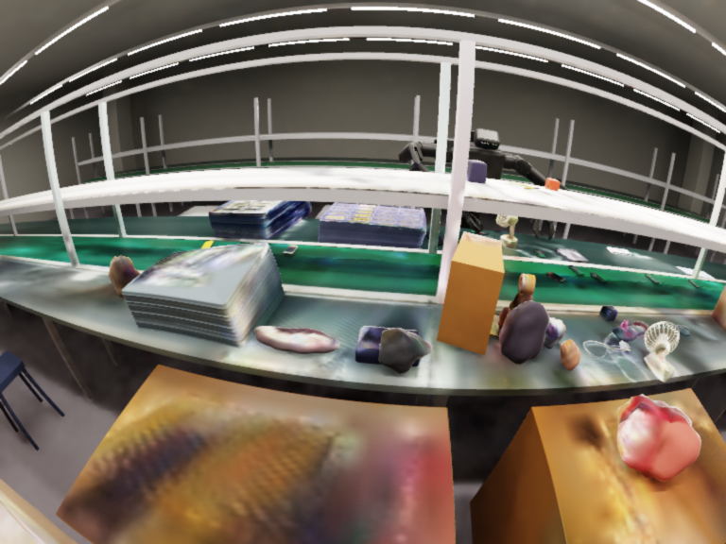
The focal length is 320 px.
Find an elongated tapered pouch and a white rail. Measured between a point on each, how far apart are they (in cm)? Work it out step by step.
Elongated tapered pouch: pixel (305, 343), depth: about 91.0 cm
White rail: pixel (377, 248), depth: about 157.8 cm
Offset across the image: about 39.7 cm
Depth offset = 157.8 - 91.0 = 66.8 cm
Total distance = sqrt(offset across the image^2 + depth offset^2) = sqrt(39.7^2 + 66.8^2) = 77.7 cm
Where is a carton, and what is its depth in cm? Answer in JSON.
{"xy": [458, 320], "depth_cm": 89.5}
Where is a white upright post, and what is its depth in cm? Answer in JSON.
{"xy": [444, 84], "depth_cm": 117.9}
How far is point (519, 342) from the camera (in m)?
0.85
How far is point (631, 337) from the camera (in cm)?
91.1
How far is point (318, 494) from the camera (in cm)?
57.4
